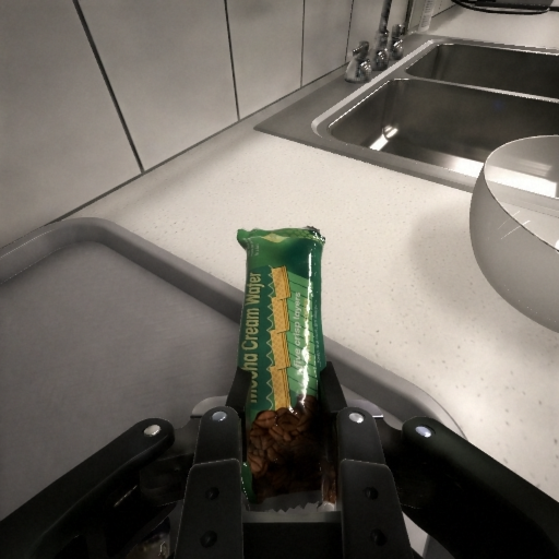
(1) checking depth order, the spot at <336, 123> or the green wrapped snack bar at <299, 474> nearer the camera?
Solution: The green wrapped snack bar at <299, 474>.
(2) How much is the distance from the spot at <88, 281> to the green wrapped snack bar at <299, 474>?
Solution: Approximately 252 mm.
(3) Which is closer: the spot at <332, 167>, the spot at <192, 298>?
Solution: The spot at <192, 298>.
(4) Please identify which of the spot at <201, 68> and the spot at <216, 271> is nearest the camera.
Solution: The spot at <216, 271>.
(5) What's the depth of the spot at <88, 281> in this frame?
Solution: Approximately 271 mm.
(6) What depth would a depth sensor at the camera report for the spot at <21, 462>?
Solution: Approximately 177 mm.
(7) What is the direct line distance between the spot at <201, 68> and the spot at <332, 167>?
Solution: Approximately 224 mm.
